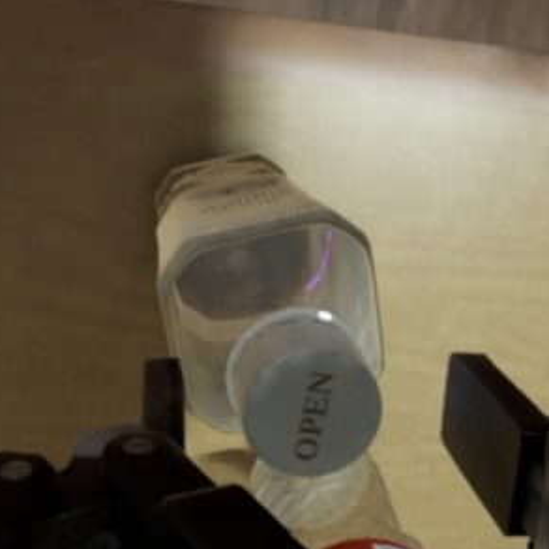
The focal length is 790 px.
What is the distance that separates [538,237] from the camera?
0.40 meters

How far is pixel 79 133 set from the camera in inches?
13.86

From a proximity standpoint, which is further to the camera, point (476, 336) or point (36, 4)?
point (476, 336)

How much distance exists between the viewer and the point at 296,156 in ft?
1.21

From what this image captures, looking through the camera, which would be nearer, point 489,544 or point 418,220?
point 418,220

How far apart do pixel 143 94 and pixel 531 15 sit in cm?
92.3

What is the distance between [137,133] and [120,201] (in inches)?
1.23

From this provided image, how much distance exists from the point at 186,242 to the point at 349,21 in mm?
961

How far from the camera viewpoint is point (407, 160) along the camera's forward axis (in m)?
0.38

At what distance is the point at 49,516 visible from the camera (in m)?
0.11

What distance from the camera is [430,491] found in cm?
42.5

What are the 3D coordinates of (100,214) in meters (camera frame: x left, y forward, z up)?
(0.081, 0.362, 0.028)

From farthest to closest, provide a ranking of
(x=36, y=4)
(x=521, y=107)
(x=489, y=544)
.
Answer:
(x=489, y=544) → (x=521, y=107) → (x=36, y=4)

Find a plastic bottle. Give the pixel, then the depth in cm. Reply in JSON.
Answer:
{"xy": [214, 259], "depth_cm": 20.2}

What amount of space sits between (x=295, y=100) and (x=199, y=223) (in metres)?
0.15

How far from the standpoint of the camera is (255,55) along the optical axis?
356 millimetres

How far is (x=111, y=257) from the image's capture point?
0.37m

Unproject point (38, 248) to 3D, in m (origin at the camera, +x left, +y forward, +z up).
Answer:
(0.110, 0.362, 0.012)
